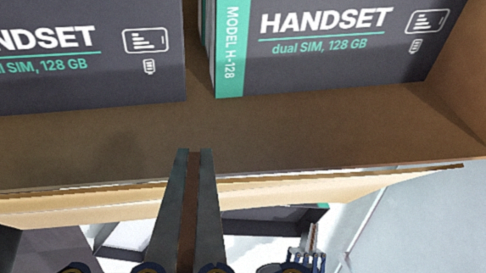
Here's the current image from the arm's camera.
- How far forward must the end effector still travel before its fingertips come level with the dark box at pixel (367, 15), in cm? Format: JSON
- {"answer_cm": 16.0}
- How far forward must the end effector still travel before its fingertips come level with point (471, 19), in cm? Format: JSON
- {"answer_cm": 16.3}
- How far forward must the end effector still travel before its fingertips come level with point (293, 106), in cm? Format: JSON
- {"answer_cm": 15.0}
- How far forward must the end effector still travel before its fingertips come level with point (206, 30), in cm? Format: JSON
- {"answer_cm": 21.7}
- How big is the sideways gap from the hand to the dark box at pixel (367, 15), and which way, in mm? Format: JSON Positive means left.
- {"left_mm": -126}
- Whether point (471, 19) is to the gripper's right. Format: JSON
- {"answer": true}
